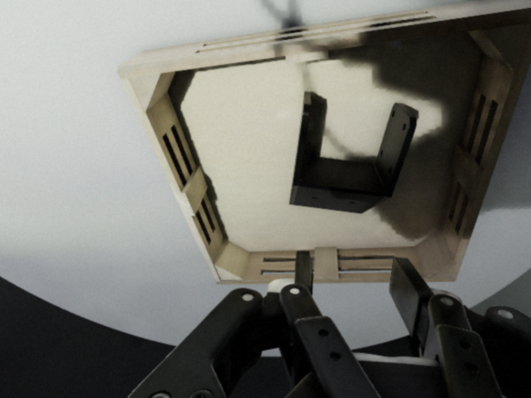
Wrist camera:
Could you work out the full three-part move from my fingertips to the spot at column 445, row 159 (inches)? Leave out the unit. Positive means right and up and forward.
Answer:
[4.8, 1.3, 6.9]
Lateral offset direction of the spot at column 386, row 260 relative to the TCP: left or right?
Answer:
right
In the wrist camera, up or down from the end effector centerline, how far is the black angular bracket @ column 348, row 192 (inches)? Leave out the unit. Use signs: + is up.
Answer:
0.5
Determine the axial distance between the fingertips and the black angular bracket @ column 348, row 192. (Unit: inches) Leave out the unit.
Answer:
4.6
How far off is the spot at column 386, row 260 from whoever took this picture (inches)? Leave out the unit.
Answer:
15.4
